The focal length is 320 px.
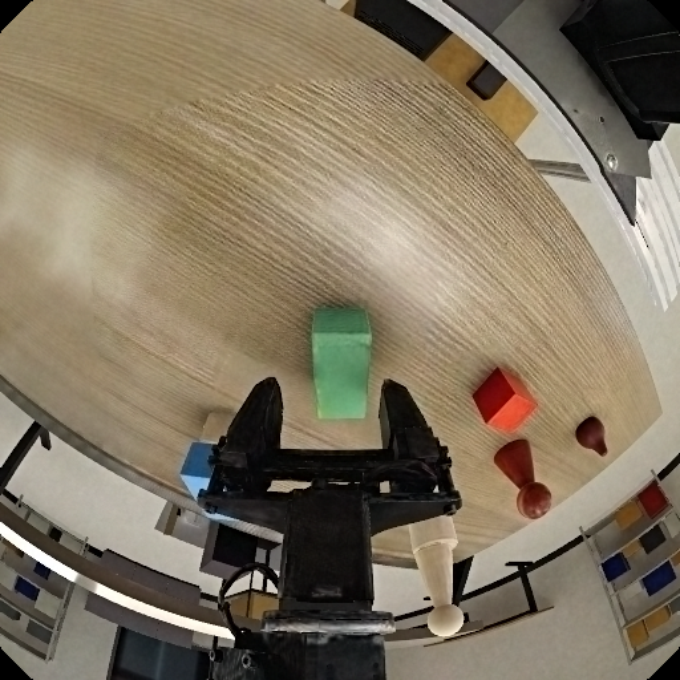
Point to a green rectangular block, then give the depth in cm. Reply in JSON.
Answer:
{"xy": [341, 380], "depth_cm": 16.6}

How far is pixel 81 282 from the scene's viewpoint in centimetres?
16.0

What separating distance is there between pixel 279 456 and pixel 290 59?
0.182 meters

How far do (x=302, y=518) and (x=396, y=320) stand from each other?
0.123m

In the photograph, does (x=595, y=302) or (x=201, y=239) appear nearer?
(x=201, y=239)

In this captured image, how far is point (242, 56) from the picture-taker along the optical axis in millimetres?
104

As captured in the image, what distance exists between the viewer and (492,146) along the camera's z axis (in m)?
0.129

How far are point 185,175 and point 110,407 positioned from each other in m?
0.203

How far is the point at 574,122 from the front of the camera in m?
0.111

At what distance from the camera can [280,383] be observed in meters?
0.204

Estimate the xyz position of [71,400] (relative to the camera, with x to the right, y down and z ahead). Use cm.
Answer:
(-25.1, 5.6, 21.6)

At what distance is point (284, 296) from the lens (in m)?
0.172

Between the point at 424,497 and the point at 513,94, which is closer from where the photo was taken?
the point at 424,497

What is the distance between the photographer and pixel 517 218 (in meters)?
0.149

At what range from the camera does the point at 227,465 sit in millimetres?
112

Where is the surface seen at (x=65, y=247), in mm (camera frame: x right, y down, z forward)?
(-181, -61, 147)

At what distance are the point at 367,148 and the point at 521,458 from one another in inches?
10.36

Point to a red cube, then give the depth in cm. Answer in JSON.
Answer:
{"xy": [505, 391], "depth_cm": 18.4}

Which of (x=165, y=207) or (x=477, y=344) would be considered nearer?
(x=165, y=207)
